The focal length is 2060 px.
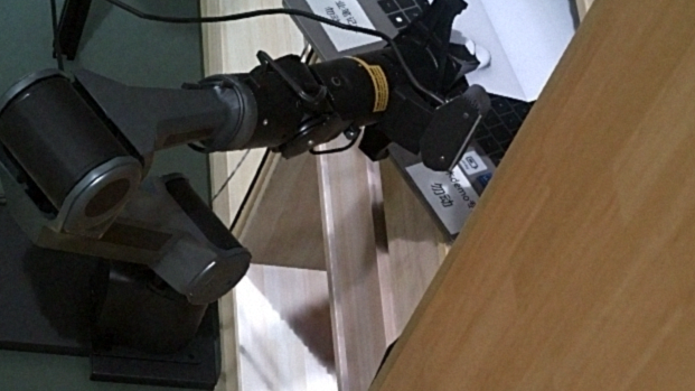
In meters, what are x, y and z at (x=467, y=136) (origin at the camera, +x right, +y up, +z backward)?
(0.094, 0.047, -1.623)

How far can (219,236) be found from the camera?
5.342 feet

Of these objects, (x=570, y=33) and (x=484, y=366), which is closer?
(x=484, y=366)

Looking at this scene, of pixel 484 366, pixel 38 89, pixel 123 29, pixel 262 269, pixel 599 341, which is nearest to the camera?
pixel 599 341

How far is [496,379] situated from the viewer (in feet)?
4.758

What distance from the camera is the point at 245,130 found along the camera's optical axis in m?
1.496

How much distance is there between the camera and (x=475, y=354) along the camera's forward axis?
149.7 cm

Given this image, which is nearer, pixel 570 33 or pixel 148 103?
pixel 148 103

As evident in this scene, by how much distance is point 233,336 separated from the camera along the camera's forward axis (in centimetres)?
266.6

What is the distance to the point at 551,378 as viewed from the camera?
1354 mm

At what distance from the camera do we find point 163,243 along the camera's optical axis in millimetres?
1572

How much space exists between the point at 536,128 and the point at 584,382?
21.0 cm

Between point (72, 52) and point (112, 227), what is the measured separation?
17.76 inches

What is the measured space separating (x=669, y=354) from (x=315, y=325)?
1.500m

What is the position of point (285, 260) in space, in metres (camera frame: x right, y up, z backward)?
(-0.080, -0.085, -2.698)

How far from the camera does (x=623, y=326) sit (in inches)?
49.32

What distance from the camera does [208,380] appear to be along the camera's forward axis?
1.730 meters

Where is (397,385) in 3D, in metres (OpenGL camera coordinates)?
(0.041, -0.153, -1.660)

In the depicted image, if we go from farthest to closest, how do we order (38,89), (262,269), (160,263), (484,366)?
(262,269)
(160,263)
(484,366)
(38,89)

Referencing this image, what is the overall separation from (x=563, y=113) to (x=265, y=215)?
1.257 m

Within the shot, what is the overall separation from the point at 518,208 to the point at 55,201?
0.323 m

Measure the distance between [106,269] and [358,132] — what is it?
0.776ft

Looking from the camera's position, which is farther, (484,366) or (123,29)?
(123,29)
